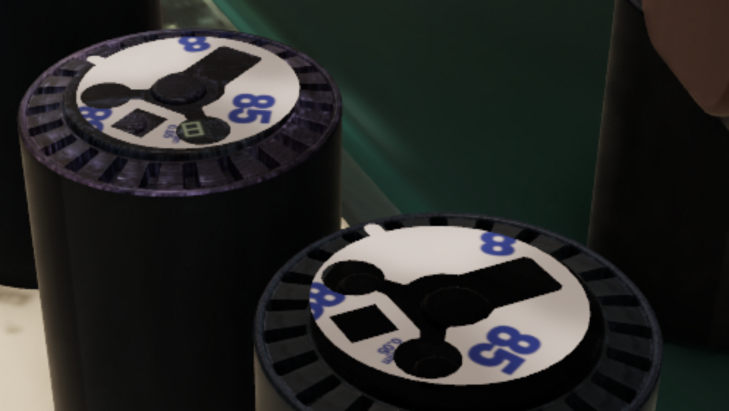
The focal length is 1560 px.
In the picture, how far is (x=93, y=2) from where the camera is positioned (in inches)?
13.33

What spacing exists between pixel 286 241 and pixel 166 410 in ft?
0.14

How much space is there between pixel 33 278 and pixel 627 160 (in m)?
0.14

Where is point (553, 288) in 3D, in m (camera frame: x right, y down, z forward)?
(0.029, 0.013, 0.242)

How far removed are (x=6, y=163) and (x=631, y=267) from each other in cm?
15.0

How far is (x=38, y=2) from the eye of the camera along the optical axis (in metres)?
0.33

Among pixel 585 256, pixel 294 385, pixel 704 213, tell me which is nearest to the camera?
pixel 294 385

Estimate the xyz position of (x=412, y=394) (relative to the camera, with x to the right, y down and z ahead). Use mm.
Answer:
(7, 26, 221)

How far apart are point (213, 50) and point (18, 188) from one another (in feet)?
0.27

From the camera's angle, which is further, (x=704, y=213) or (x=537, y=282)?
(x=704, y=213)

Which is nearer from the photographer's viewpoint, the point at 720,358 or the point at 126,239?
the point at 126,239

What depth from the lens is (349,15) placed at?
1.720 ft

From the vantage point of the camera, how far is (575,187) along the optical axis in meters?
0.44

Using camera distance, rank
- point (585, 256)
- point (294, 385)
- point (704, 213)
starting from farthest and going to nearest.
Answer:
1. point (704, 213)
2. point (585, 256)
3. point (294, 385)

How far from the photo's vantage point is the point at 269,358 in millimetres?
231

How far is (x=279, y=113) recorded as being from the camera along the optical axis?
0.28 m

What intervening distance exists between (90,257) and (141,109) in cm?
2.8

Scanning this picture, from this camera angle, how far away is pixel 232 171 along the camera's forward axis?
0.902 ft

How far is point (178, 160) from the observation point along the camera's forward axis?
10.75 inches

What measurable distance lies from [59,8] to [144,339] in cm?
8.8

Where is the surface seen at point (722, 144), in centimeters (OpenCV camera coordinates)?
(7.8, -1.3, 35.0)

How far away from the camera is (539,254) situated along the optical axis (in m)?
0.25
